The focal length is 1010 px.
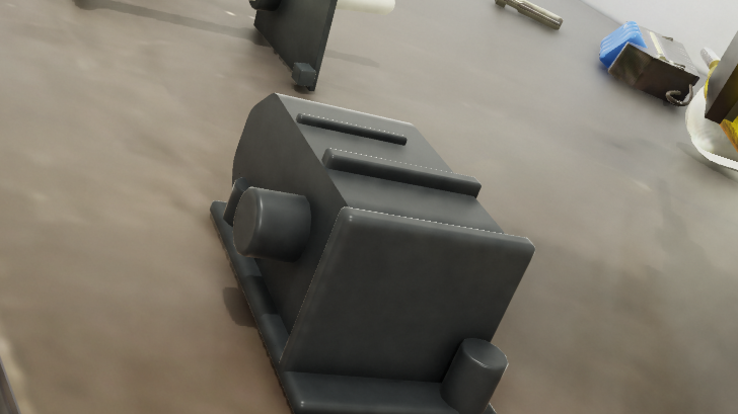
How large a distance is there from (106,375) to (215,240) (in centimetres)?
5.2

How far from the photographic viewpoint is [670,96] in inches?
18.50

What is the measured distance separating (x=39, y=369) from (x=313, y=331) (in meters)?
0.04

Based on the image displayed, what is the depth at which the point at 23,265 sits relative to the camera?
0.17m

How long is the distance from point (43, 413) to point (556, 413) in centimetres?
9.3

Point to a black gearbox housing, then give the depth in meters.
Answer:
[354, 261], 0.155 meters

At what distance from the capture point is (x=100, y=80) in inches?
9.76

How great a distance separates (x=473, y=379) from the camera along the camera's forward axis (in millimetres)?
166

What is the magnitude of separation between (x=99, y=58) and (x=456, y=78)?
0.502 ft

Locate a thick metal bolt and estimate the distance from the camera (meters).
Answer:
(521, 8), 0.539 meters

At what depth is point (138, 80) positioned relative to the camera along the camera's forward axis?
0.843ft

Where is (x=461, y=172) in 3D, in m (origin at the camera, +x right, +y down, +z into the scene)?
(0.026, -0.010, 0.284)

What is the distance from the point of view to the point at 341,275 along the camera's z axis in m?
0.15

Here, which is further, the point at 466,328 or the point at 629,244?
the point at 629,244

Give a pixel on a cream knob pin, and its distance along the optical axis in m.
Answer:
(299, 8), 0.303 m

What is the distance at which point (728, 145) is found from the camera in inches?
15.30

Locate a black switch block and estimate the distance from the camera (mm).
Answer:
(672, 69), 474 mm

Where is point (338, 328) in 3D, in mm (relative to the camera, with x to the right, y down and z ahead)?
(-5, 19, 161)

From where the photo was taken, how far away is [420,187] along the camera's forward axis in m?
0.18

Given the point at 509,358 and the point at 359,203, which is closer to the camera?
the point at 359,203
